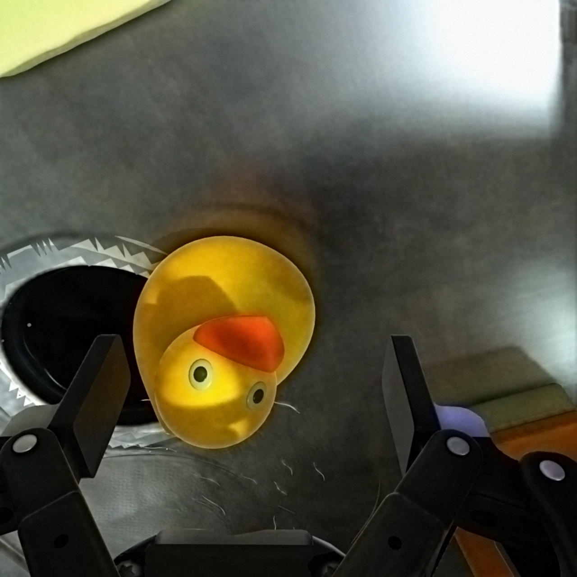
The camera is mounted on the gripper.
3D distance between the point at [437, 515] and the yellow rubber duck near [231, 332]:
6.3 centimeters.
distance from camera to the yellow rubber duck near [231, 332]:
11.9 centimeters.
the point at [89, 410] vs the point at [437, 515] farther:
The point at [89, 410].
